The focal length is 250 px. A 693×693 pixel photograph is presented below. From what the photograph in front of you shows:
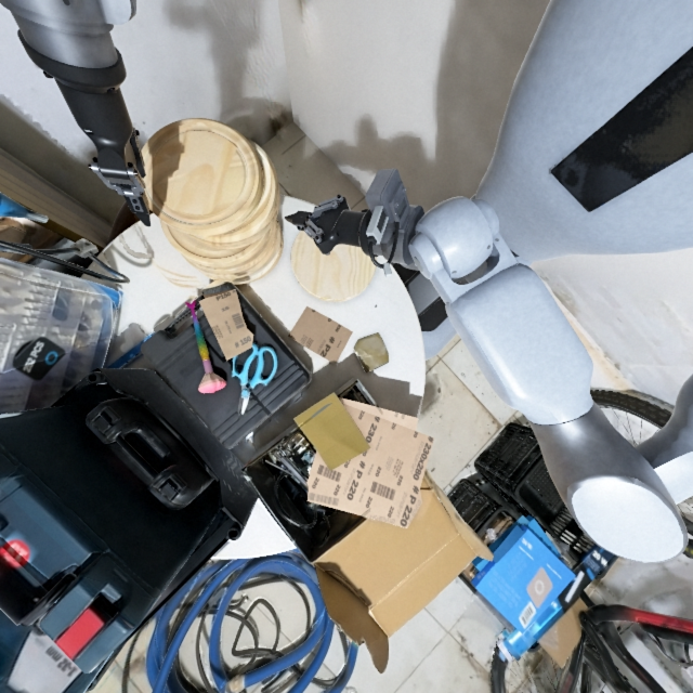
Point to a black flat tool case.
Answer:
(262, 404)

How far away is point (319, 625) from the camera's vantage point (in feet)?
3.75

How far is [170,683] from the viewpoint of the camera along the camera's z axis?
1.04 m

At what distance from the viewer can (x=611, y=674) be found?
0.87m

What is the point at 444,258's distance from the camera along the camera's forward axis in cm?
29.4

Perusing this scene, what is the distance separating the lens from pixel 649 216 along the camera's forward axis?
23.2 cm

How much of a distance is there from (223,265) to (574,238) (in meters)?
0.55

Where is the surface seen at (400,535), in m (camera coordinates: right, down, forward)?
(0.110, 0.389, 0.519)

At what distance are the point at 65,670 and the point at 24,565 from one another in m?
0.17

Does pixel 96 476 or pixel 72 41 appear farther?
pixel 96 476

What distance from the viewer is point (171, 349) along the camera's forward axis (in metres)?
0.51

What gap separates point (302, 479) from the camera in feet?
1.65

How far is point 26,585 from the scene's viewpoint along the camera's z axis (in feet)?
0.93

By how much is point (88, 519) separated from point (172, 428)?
0.535 feet

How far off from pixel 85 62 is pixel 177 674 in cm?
194.6

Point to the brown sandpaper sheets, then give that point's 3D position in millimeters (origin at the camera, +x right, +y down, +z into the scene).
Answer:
[397, 452], at (101, 207, 494)

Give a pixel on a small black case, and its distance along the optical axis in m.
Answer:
(153, 445), 0.427 m

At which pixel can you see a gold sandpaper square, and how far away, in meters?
(339, 441), 0.495 meters

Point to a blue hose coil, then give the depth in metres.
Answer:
(166, 671), 0.911 metres

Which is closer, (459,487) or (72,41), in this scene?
(72,41)

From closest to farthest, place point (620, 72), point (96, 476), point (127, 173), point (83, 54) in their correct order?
1. point (620, 72)
2. point (83, 54)
3. point (127, 173)
4. point (96, 476)

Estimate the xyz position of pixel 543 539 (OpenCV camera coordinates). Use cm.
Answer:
(78.6, 77.3, 100.9)

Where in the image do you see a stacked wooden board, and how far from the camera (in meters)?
(205, 160), 0.431 meters
